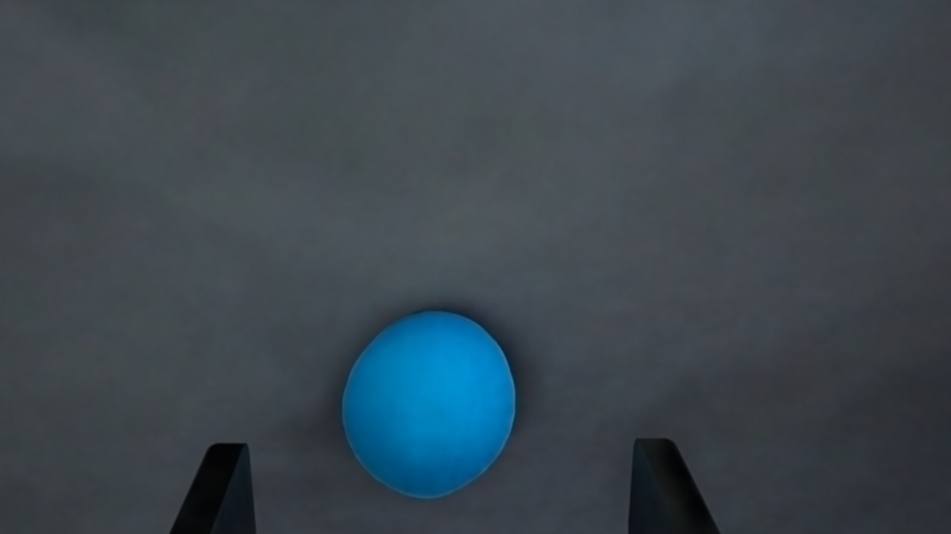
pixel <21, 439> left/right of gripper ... left
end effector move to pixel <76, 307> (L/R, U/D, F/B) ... left 7.1 centimetres, then up 2.1 centimetres, then forward 2.7 centimetres
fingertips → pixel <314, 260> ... 4.6 centimetres
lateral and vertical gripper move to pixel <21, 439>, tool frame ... left 9.0 centimetres, then down 1.2 centimetres
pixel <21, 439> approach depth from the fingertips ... 3.3 centimetres
